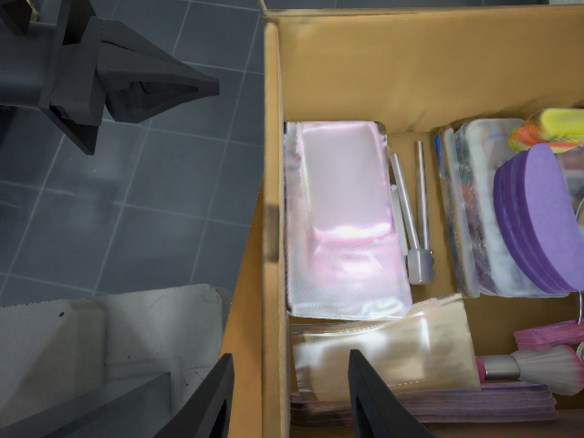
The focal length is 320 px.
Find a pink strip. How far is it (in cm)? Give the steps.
Position in the image: (523, 338)
Edge pixels: (548, 324), (552, 347)
Apparent size = √((552 - 548)² + (347 - 324)²) = 23 px
Real size ≈ 1.5 cm
Distance from the camera = focal length × real size / apparent size = 320 × 1.5 / 23 = 20.9 cm
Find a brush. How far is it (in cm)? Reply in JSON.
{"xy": [531, 364], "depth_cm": 20.3}
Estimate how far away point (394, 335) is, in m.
0.192
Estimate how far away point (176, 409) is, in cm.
70.6
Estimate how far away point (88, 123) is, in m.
0.210
